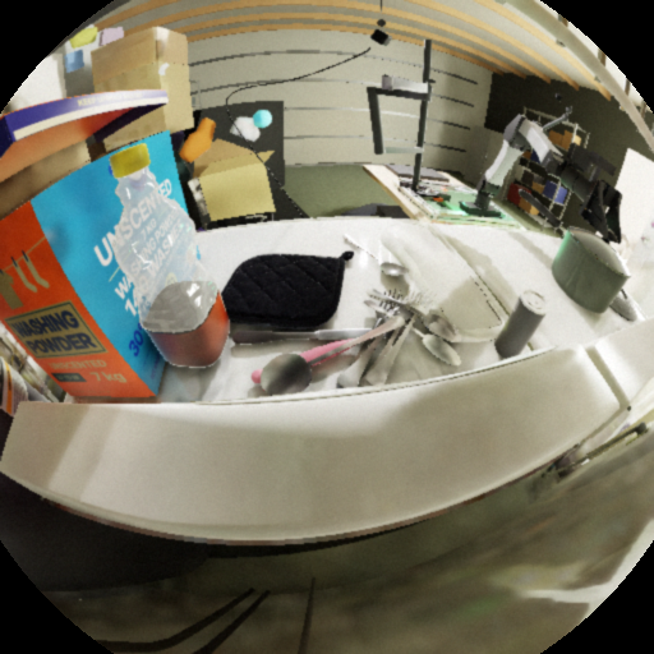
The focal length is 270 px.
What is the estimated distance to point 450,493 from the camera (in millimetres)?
81

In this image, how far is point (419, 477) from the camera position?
0.084 meters

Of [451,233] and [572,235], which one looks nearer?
[572,235]

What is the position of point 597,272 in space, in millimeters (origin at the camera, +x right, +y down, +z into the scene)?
(535, -108, 332)

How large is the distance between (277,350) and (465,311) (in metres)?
0.269

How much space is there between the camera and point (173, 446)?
124 mm

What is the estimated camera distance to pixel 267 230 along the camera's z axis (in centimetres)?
52.0

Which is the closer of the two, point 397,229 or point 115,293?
point 115,293

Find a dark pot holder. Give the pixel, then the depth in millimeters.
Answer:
(304,279), 383 millimeters

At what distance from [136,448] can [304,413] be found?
0.415 ft

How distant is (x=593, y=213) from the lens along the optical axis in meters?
0.325

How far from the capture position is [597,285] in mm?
342

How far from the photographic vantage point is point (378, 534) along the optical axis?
820 millimetres

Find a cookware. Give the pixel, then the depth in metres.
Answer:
(618, 266), 0.298 metres

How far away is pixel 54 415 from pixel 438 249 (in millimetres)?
625

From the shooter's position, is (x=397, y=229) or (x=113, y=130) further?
(x=397, y=229)

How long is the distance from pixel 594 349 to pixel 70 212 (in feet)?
1.856

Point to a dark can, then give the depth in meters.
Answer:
[521,334], 0.266 meters

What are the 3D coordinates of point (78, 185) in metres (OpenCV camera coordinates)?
(-0.203, -0.116, 0.130)

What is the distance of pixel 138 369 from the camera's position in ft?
0.758

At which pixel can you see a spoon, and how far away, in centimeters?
(279, 380), 27.3 centimeters

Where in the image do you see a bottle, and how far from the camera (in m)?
(185,291), 0.228 m
